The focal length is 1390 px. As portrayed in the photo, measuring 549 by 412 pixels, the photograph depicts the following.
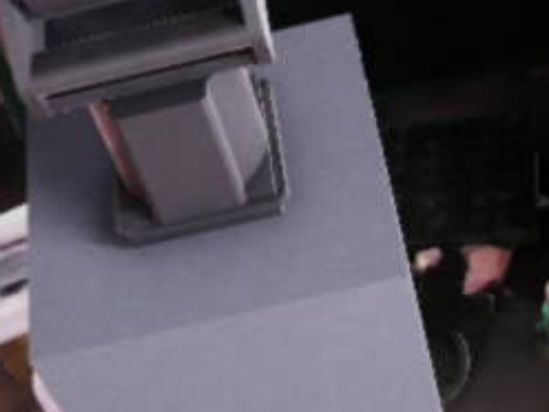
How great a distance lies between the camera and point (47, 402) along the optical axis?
0.970 m

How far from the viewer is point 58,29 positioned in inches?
19.45

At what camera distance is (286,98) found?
557 mm

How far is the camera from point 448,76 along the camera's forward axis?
1092mm

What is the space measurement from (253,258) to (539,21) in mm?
616

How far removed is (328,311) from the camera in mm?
499

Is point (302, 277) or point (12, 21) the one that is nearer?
point (12, 21)

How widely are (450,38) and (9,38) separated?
2.154 feet

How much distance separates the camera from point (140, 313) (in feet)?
1.653

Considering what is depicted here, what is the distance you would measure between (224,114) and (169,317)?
7.6 cm

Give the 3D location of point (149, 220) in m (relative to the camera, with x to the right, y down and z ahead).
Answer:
(-0.046, 0.005, 0.513)

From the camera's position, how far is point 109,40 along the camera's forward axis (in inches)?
18.25

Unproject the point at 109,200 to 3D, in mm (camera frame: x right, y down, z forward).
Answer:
(-64, -2, 543)

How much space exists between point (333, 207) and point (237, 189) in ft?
0.124

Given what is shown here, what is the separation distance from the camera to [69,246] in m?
0.532

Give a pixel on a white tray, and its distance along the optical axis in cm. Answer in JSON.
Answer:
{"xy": [7, 315], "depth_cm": 105.8}
